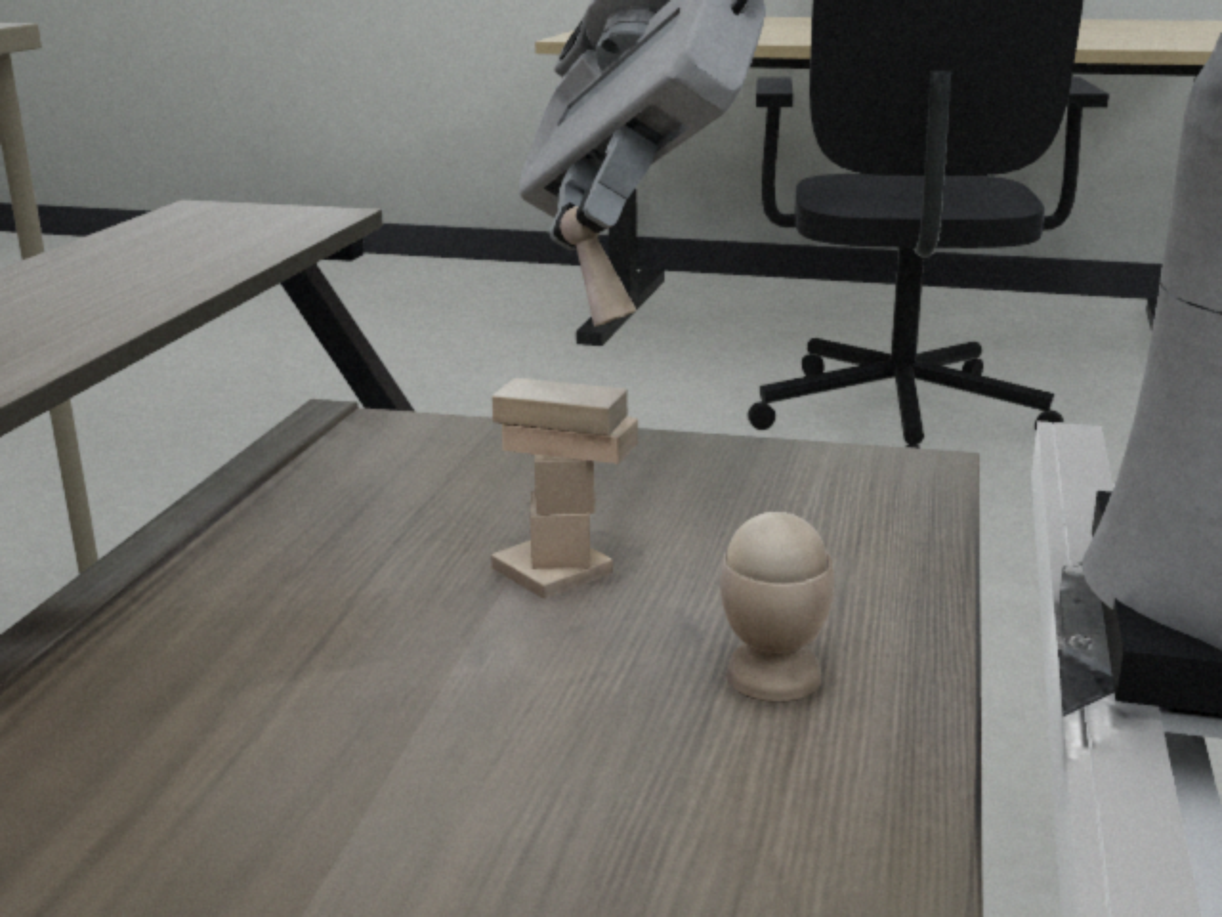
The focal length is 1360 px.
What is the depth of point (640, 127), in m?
0.69
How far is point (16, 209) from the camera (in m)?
2.03
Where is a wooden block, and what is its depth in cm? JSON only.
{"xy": [539, 394], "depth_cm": 66.5}
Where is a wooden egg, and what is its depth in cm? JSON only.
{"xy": [800, 551], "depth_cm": 56.3}
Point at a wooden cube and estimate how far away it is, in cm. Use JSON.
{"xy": [571, 535], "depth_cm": 68.0}
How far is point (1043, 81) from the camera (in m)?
2.41
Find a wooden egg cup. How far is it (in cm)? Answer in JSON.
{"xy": [776, 667], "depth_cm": 58.6}
